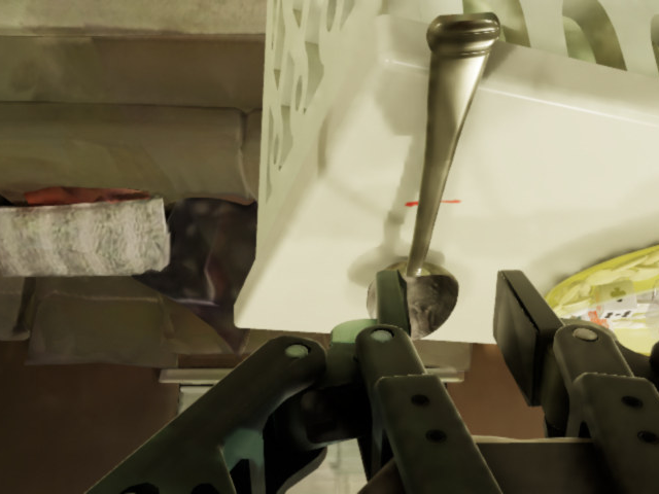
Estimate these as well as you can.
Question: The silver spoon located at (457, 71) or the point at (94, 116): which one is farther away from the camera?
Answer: I think the point at (94, 116).

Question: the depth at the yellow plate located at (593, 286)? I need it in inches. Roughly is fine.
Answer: Its depth is about 10in.

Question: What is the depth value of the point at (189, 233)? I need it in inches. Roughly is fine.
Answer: It's about 71in away.

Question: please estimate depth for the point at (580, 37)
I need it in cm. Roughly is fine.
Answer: 56cm.

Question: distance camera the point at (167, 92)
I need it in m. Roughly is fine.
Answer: Approximately 1.59m.

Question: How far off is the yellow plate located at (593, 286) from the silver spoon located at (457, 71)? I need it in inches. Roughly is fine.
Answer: 6in

